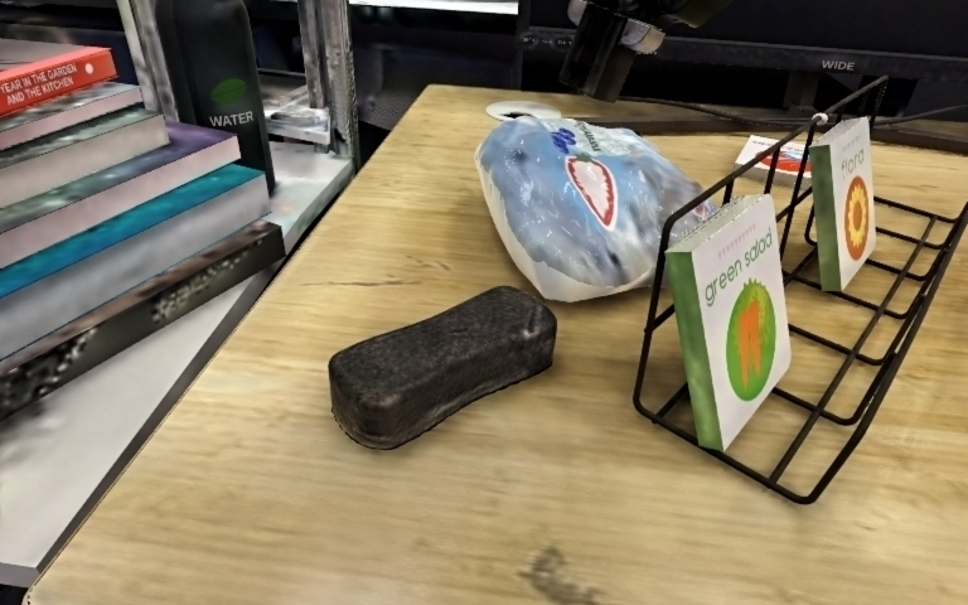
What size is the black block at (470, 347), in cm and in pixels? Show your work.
Real size ≈ 12.9 cm
Edge pixels: (334, 416), (549, 309)
Size in the image = √((549 − 334)² + (416 − 309)²) = 240 px
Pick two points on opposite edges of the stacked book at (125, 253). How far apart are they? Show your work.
Real size ≈ 5.1 cm
Edge pixels: (107, 220), (142, 283)
Size in the image = √((142 − 107)² + (283 − 220)²) = 72 px
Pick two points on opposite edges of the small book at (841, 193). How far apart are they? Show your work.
Real size ≈ 10.9 cm
Edge pixels: (837, 124), (847, 283)
Size in the image = √((847 − 837)² + (283 − 124)²) = 159 px
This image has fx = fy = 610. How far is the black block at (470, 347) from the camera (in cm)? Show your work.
Distance from the camera = focal length × real size ÷ size in the image = 610 × 12.9 ÷ 240 = 32.8 cm
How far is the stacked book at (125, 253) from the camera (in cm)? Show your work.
Distance from the camera = focal length × real size ÷ size in the image = 610 × 5.1 ÷ 72 = 43.2 cm
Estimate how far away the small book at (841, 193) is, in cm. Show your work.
Distance from the camera = focal length × real size ÷ size in the image = 610 × 10.9 ÷ 159 = 41.8 cm
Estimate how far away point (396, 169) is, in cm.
58.4
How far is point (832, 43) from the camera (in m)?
0.68
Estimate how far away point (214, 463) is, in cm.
28.1
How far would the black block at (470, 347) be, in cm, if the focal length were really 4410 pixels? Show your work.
Distance from the camera = focal length × real size ÷ size in the image = 4410 × 12.9 ÷ 240 = 237.0 cm
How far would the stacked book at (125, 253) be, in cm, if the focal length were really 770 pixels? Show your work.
Distance from the camera = focal length × real size ÷ size in the image = 770 × 5.1 ÷ 72 = 54.5 cm
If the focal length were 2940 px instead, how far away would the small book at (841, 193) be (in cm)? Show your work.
Distance from the camera = focal length × real size ÷ size in the image = 2940 × 10.9 ÷ 159 = 201.5 cm
